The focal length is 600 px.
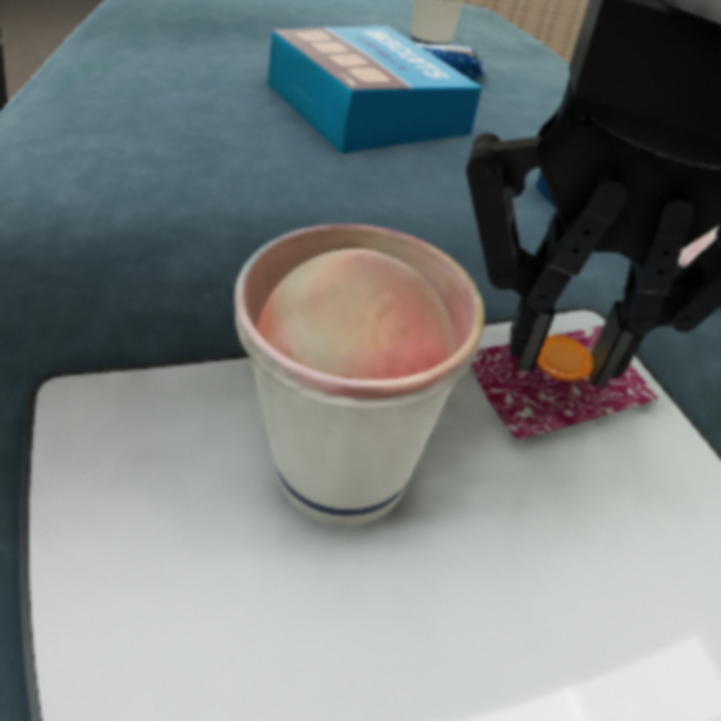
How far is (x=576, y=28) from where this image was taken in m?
0.995

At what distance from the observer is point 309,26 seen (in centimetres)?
71.3

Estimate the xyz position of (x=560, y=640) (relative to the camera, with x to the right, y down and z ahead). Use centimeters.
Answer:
(6.5, 10.3, 19.1)

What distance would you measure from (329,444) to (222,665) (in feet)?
0.282

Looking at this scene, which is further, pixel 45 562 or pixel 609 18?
pixel 45 562

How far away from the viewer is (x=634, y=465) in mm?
248

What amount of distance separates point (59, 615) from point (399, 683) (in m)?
0.116

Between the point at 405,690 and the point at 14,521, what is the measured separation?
15.6 centimetres

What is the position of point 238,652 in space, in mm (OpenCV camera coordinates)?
(-44, 97, 182)

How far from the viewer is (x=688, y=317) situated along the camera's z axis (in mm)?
222

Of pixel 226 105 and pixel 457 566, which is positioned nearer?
pixel 457 566

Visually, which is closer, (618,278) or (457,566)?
(457,566)

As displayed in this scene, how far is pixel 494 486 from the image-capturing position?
0.238 m

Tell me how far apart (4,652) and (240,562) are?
96 millimetres

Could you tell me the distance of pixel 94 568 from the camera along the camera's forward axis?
0.195m

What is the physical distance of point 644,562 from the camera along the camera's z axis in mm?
213

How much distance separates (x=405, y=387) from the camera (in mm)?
150
